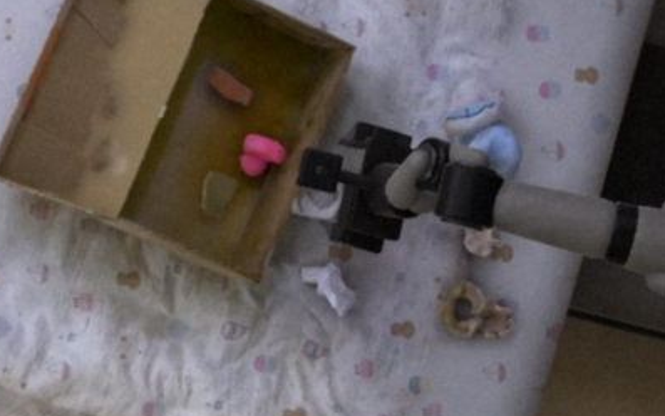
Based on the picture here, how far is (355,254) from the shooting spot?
9.643ft

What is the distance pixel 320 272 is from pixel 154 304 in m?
0.190

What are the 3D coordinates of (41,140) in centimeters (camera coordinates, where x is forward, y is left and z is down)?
(286.0, 32.1, -7.5)

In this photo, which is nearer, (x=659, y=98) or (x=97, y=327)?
(x=97, y=327)

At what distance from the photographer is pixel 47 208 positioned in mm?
2916

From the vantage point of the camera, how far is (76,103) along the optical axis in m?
2.854

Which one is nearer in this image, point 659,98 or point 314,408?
point 314,408

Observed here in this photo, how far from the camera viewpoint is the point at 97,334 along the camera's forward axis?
9.469 feet

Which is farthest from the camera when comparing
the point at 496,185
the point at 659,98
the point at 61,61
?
the point at 659,98

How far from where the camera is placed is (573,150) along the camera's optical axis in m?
2.937

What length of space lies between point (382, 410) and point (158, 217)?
0.329 m

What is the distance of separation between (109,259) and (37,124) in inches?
6.77

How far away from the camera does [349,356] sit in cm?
292.5

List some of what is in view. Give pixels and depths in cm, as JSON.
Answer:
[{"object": "brown cardboard box", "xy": [129, 119], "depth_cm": 280.8}, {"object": "translucent olive flat sheet", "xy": [216, 185], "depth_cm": 291.4}]

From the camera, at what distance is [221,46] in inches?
114.97

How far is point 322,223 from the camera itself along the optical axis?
113.08 inches

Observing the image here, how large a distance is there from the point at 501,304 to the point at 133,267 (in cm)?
41.4

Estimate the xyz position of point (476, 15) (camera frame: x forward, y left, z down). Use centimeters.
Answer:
(295.0, -16.3, -21.7)
